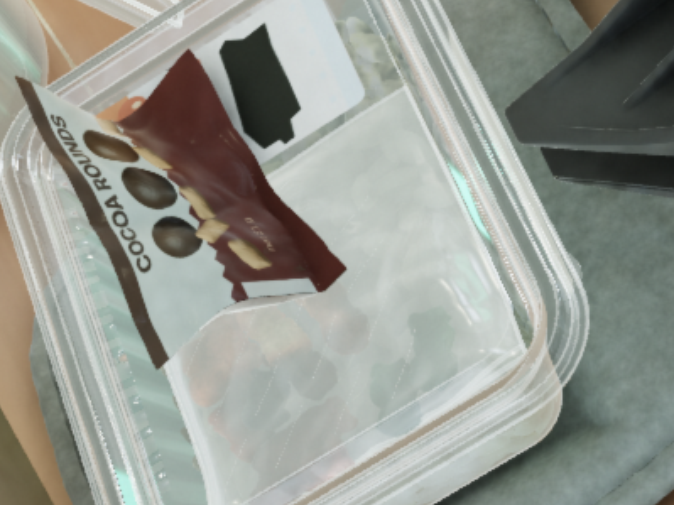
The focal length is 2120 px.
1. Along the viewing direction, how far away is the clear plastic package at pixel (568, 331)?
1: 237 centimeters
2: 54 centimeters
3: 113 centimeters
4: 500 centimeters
2
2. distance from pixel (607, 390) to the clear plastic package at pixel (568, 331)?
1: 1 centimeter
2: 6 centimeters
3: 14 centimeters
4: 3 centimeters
2
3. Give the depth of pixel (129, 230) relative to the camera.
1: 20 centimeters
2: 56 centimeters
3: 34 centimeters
2
